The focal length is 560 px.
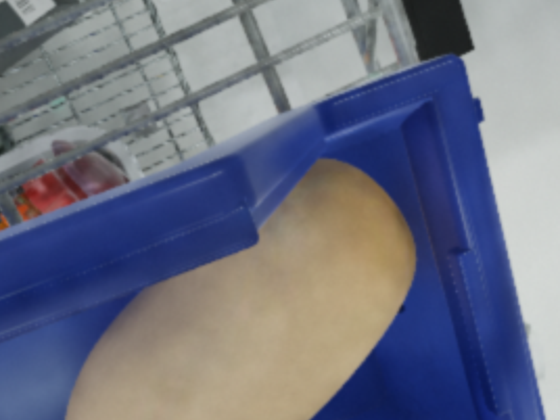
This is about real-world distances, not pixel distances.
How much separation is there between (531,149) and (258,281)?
3.375 feet

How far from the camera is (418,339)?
187 mm

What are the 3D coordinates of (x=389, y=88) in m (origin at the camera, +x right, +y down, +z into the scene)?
(0.023, -0.026, 0.134)

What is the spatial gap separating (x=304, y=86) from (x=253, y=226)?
89.8 cm

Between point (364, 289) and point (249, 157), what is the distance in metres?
0.09

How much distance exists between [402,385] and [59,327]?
0.419 feet

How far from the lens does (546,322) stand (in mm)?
1116

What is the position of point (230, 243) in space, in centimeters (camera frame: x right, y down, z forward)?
(-0.6, 0.4, 6.8)

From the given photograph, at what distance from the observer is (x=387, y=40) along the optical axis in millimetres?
974

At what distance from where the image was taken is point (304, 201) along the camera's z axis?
145mm

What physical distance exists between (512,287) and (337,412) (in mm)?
101

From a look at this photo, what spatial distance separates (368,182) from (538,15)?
1021 mm

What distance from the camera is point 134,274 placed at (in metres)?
0.07

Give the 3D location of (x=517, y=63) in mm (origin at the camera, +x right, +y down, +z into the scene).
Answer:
(391, -236, 1040)

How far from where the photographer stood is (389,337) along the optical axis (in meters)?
0.21

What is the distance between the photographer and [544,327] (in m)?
1.12

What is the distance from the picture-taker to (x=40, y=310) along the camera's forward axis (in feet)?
0.20

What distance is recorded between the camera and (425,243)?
165 millimetres
